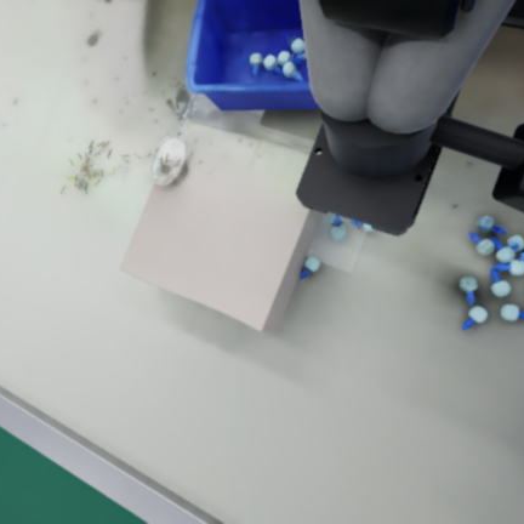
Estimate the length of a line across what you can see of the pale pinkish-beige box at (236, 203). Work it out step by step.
Real span ~ 14.9 cm
Edge pixels: (197, 301), (262, 138)
Span in the image = sqrt((262 - 197)**2 + (301 - 138)**2) = 175 px
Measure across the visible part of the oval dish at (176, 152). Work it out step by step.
Real span ~ 4.5 cm
Edge pixels: (160, 184), (176, 136)
Span in the image = sqrt((176 - 160)**2 + (184 - 136)**2) = 51 px
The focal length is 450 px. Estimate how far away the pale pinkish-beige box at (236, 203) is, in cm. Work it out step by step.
Depth = focal length * real span / span in the image = 450 * 14.9 / 175 = 38.3 cm
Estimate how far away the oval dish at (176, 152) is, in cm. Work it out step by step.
Depth = focal length * real span / span in the image = 450 * 4.5 / 51 = 39.7 cm
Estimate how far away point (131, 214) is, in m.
0.473
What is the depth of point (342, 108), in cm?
19.6
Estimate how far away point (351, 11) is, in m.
0.162
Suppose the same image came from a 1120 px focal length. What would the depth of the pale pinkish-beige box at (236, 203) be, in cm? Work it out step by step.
Depth = focal length * real span / span in the image = 1120 * 14.9 / 175 = 95.4 cm
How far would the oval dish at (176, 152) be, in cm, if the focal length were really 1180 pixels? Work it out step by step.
Depth = focal length * real span / span in the image = 1180 * 4.5 / 51 = 104.1 cm
